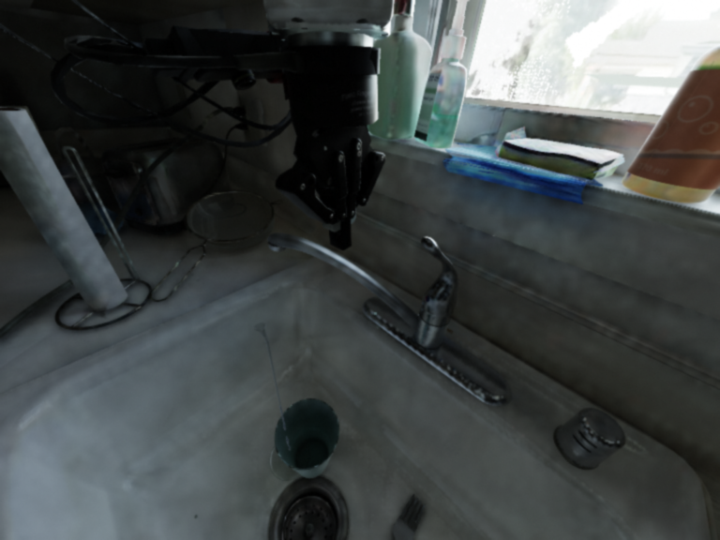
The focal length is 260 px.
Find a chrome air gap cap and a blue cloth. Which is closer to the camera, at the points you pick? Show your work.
Chrome air gap cap: at (601, 439), depth ≈ 26.6 cm
Blue cloth: at (511, 174), depth ≈ 31.3 cm
Compare the depths: 26.6 < 31.3
Closer: chrome air gap cap
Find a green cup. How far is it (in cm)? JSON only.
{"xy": [324, 436], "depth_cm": 44.9}
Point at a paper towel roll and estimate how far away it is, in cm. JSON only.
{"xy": [72, 241], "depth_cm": 37.0}
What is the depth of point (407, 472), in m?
0.438
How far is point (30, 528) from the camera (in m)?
0.234
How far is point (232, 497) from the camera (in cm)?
39.9
